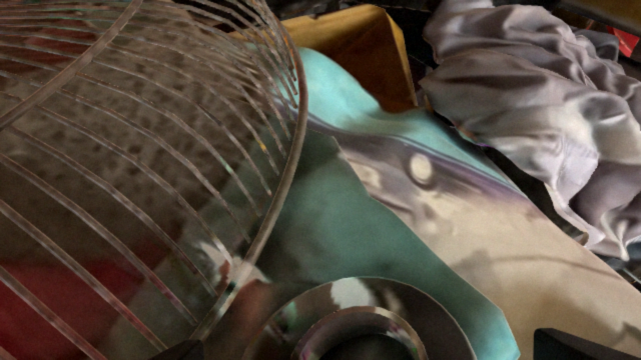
I need the distance between the fingertips and the thick ring at [316, 324]. Reply in plain English. From the end effector fingertips to the thick ring at [316, 324] it is 1.8 cm.
Compute the distance from the fingertips to point [418, 299]. Reply in plain English. The gap between the jaw tips and point [418, 299] is about 3.1 cm.
Point [410, 140], left of the hand or right of it? Reply in plain English. Relative to the end effector, point [410, 140] falls on the right.
Looking at this frame, how far are the fingertips from the electric fan at [254, 249]? Reply in plain English. Measured at the fingertips, my distance to the electric fan at [254, 249] is 6.0 cm.
Hey, is point [530, 113] within 30 cm of your fingertips right now? Write 1 for yes and 0 for no. 1
